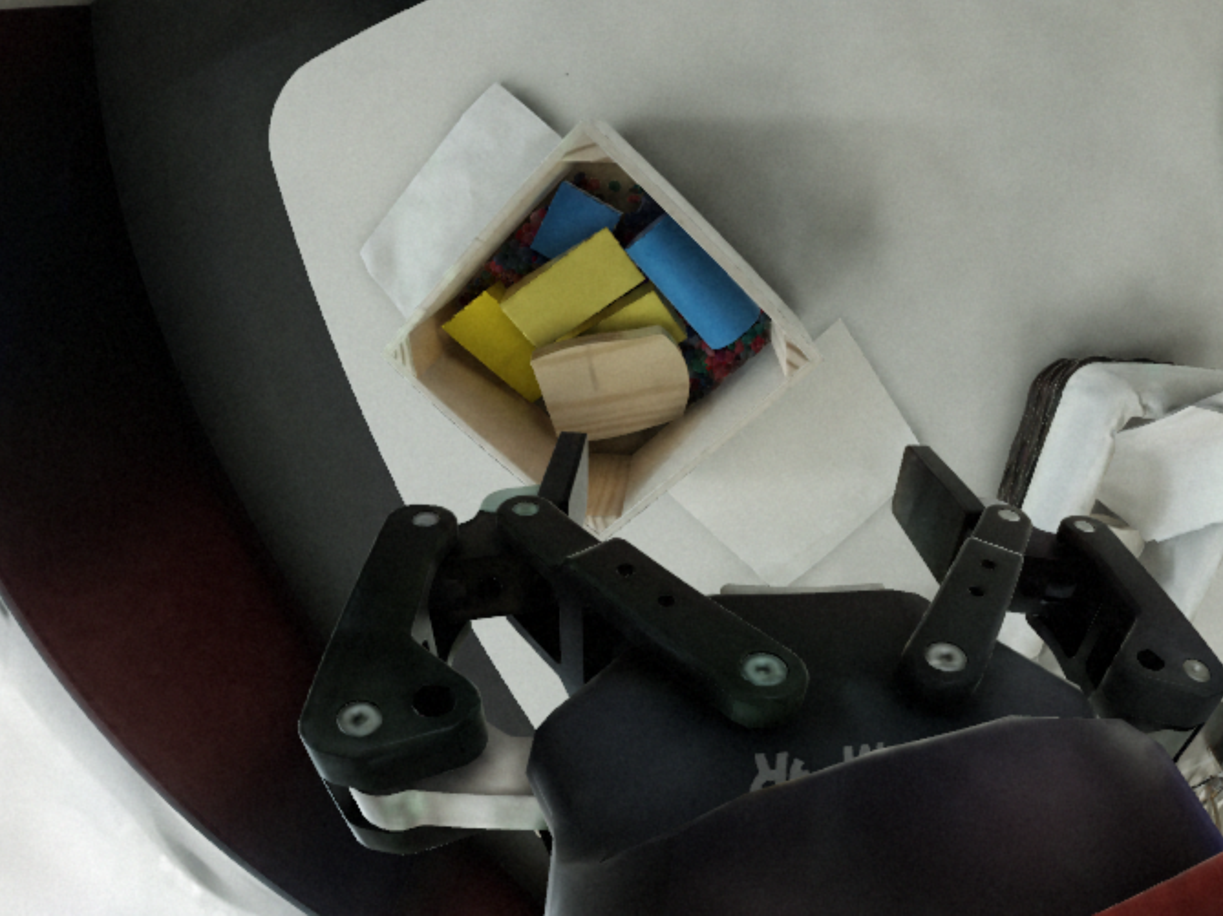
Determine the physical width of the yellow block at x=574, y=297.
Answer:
about 3.1 cm
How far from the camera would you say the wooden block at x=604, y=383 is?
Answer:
about 27.9 cm
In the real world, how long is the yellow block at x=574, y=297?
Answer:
about 5.9 cm
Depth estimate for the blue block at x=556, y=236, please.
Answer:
about 26.1 cm
